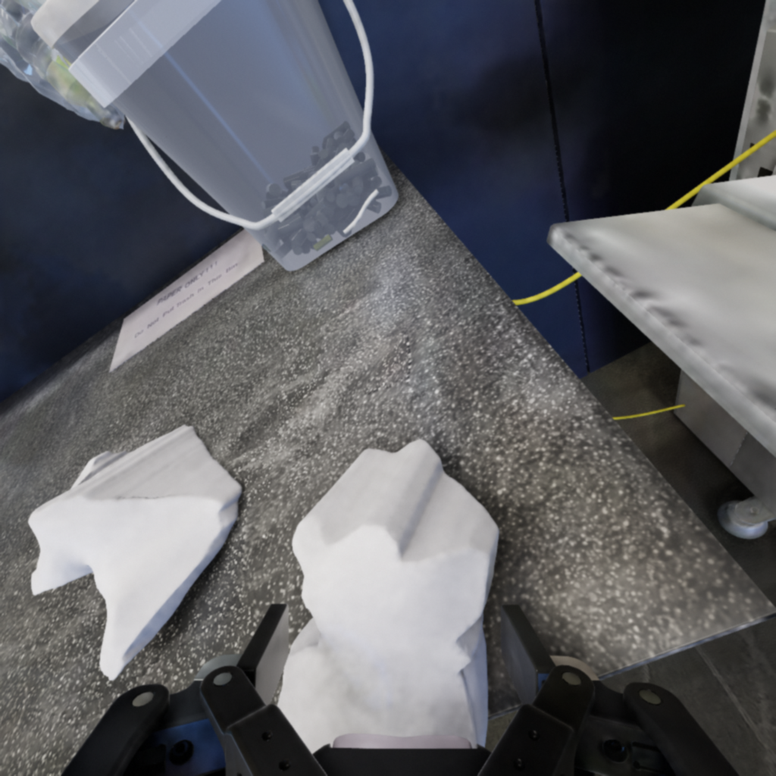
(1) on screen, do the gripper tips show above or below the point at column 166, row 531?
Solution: The gripper tips appear below the point at column 166, row 531 in the image.
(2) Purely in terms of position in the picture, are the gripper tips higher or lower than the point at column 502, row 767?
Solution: In the picture, the gripper tips appear higher than the point at column 502, row 767.
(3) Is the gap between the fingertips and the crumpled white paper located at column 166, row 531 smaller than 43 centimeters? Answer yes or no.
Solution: yes
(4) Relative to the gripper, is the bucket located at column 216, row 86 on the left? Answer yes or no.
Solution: yes
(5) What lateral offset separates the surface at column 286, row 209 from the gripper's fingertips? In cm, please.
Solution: It comes to 9.7 centimeters to the left.
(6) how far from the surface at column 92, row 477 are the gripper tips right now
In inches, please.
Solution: Around 10.5 inches to the surface at column 92, row 477.
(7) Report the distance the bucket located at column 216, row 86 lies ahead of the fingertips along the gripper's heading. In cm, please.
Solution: The bucket located at column 216, row 86 is 12.3 centimeters ahead.
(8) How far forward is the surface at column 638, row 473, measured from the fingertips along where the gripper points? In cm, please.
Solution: About 1.1 centimeters, forward only.
